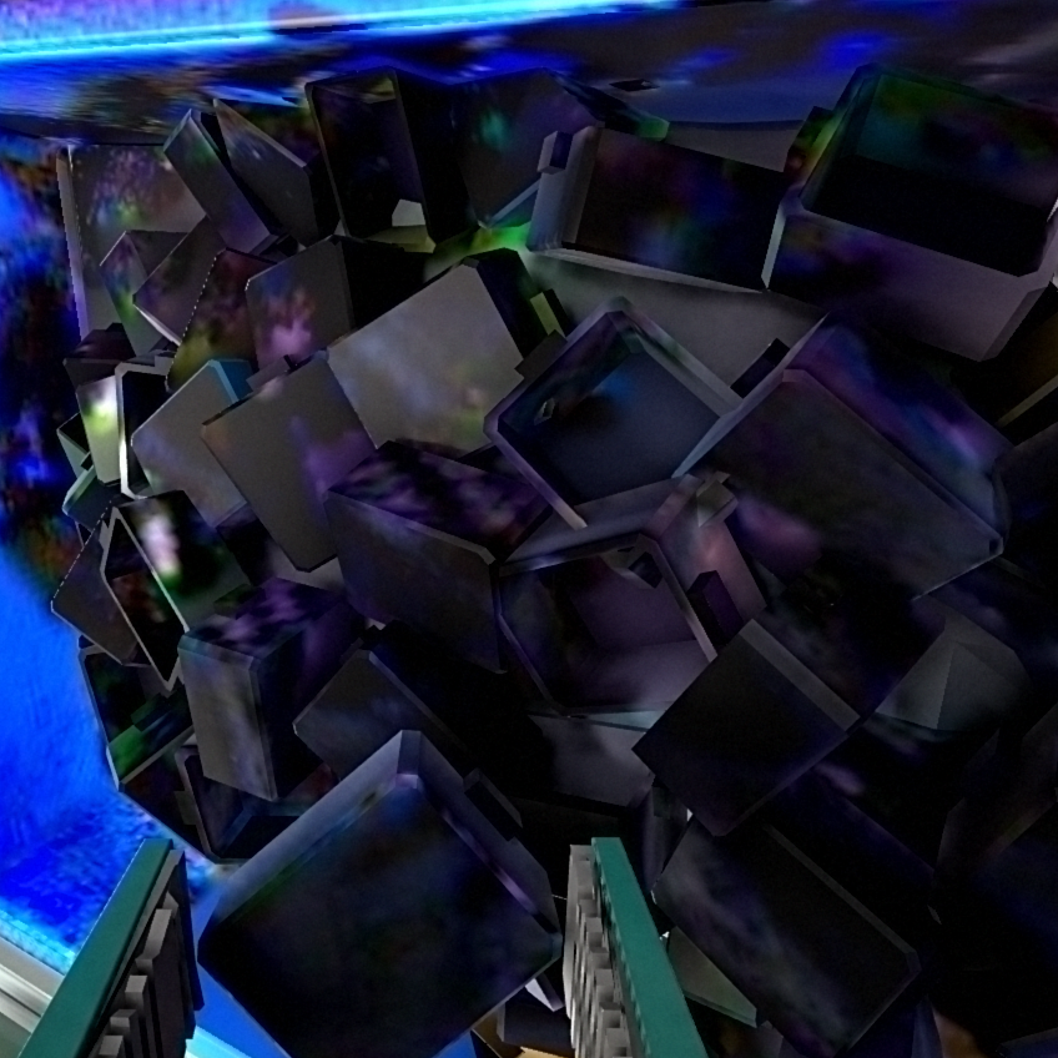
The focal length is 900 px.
Input: Edge to edge, how wide is the black box at column 402, row 926 (m)? No need to be exact. Digits only.
Output: 0.05
Input: I'd like the distance from the camera to the black box at column 402, row 926. Use m. No need to be exact. Digits only.
Output: 0.12
